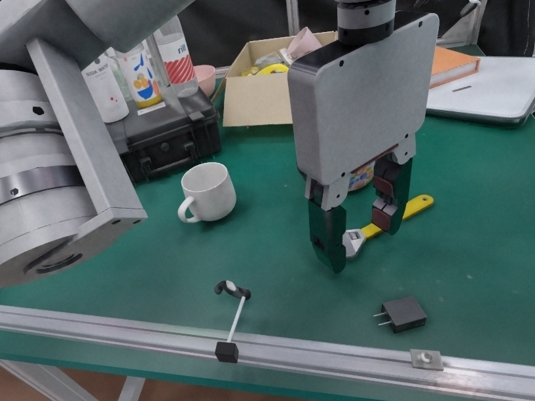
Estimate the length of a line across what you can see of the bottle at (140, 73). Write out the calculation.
Actual size ≈ 6.5 cm
Opposite edges: (125, 80), (152, 69)
Apparent size = √((152 − 125)² + (80 − 69)²) = 29 px
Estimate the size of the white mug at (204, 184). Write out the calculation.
Actual size ≈ 11.2 cm
Opposite edges: (202, 163), (208, 221)
Apparent size = √((208 − 202)² + (221 − 163)²) = 58 px
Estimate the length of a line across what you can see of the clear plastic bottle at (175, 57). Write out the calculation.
Actual size ≈ 5.9 cm
Opposite edges: (163, 61), (189, 53)
Apparent size = √((189 − 163)² + (61 − 53)²) = 27 px
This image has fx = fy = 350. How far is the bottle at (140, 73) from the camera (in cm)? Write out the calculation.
Depth = focal length × actual size / apparent size = 350 × 6.5 / 29 = 78.4 cm
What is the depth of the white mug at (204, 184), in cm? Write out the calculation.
Depth = focal length × actual size / apparent size = 350 × 11.2 / 58 = 67.6 cm
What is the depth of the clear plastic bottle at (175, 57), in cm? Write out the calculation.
Depth = focal length × actual size / apparent size = 350 × 5.9 / 27 = 76.5 cm
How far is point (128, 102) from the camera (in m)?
0.878
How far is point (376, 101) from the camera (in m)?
0.337
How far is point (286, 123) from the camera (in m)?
0.770
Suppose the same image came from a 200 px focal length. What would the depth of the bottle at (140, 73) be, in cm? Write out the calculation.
Depth = focal length × actual size / apparent size = 200 × 6.5 / 29 = 44.8 cm
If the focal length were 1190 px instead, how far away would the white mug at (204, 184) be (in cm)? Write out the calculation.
Depth = focal length × actual size / apparent size = 1190 × 11.2 / 58 = 229.8 cm
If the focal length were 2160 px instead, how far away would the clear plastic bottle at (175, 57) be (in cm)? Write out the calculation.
Depth = focal length × actual size / apparent size = 2160 × 5.9 / 27 = 472.0 cm
